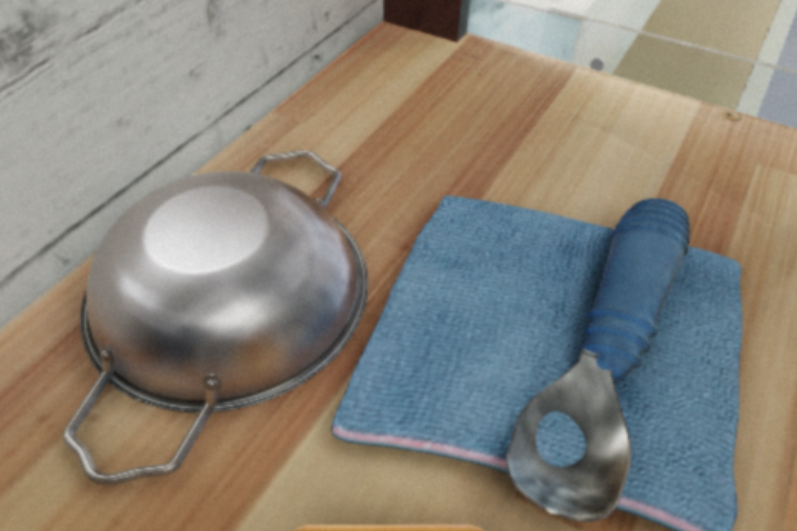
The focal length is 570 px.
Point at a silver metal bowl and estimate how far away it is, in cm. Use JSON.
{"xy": [203, 327], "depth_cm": 15.9}
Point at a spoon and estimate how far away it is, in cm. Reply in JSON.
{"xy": [588, 400], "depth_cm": 16.0}
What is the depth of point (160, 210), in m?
0.178
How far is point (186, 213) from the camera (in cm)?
17.7
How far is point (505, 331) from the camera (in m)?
0.178
